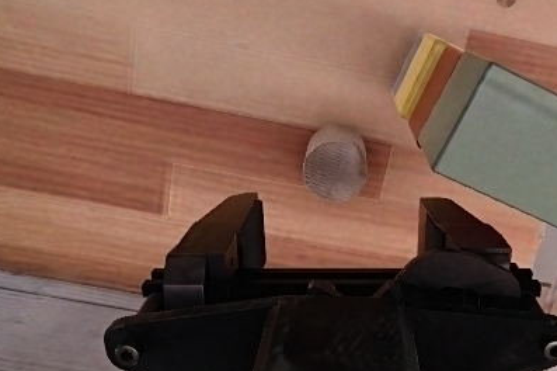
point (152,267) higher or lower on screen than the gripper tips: Lower
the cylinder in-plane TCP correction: Left 0.9 centimetres and up 0.6 centimetres
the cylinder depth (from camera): 23.4 centimetres
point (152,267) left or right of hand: Left
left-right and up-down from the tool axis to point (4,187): Left 16.9 centimetres and down 1.7 centimetres
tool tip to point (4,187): 19.1 centimetres
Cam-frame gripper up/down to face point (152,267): Down
